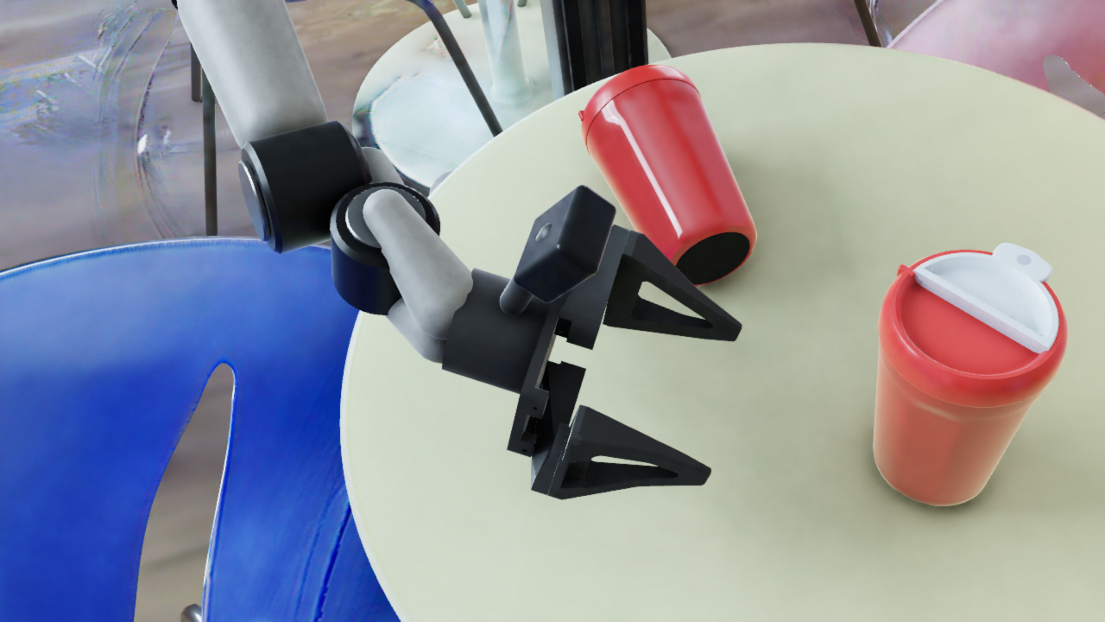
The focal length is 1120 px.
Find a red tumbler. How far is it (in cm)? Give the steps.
Pixel: (685, 200)
Edges: (627, 90), (721, 278)
Size in the image = √((721 − 627)² + (278 − 90)²) = 210 px
Real size ≈ 13.9 cm
Distance = focal length × real size / size in the image = 1120 × 13.9 / 210 = 74.1 cm
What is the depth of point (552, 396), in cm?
59.2
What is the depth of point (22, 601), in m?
0.811
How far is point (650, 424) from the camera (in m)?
0.686
